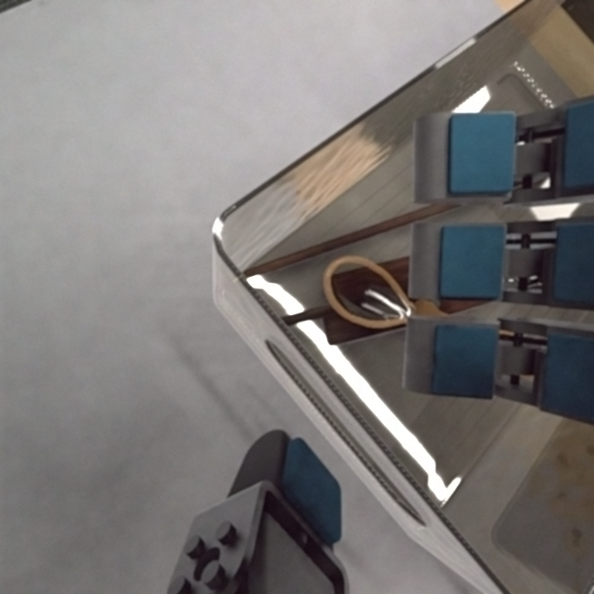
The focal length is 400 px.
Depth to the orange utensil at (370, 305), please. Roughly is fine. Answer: ~18 cm
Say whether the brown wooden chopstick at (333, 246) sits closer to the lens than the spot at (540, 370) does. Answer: no
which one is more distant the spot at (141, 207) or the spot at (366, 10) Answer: the spot at (366, 10)
